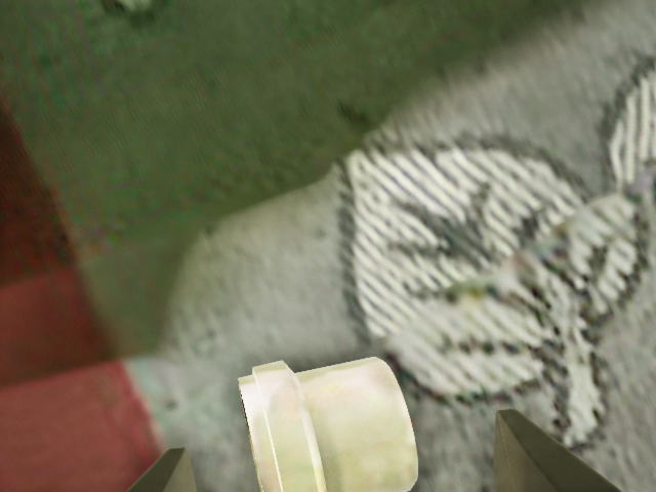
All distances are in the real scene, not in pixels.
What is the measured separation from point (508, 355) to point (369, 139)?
4.7cm

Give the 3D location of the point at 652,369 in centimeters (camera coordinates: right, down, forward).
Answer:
(5.9, 2.2, 12.7)

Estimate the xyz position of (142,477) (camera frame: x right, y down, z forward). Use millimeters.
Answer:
(-26, 33, 99)

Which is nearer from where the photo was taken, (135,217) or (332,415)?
(332,415)

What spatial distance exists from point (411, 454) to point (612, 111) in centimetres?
7.1

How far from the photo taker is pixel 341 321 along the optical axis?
12.7 centimetres

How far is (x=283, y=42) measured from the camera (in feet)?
0.410

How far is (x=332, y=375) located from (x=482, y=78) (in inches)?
2.32

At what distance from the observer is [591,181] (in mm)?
126

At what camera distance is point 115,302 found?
0.127 metres

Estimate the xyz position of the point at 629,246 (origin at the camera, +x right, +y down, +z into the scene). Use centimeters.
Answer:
(5.5, 0.0, 12.7)

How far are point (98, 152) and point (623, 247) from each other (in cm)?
9.6

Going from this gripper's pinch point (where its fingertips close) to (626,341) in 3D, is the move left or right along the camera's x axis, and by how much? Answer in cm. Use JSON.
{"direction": "right", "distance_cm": 5.2}

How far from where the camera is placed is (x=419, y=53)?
125 mm

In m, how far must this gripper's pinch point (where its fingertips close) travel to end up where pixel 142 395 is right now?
0.040

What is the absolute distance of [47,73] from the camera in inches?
4.95

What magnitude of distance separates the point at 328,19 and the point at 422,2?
17mm

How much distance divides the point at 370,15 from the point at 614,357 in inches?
2.98

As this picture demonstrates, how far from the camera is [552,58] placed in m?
0.125

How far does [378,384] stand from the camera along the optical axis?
10.8 centimetres

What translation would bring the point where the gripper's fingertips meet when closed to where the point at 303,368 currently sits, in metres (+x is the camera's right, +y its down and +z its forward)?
(-0.007, -0.012, 0.015)

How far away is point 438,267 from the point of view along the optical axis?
12.7 cm

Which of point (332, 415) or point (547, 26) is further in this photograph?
point (547, 26)
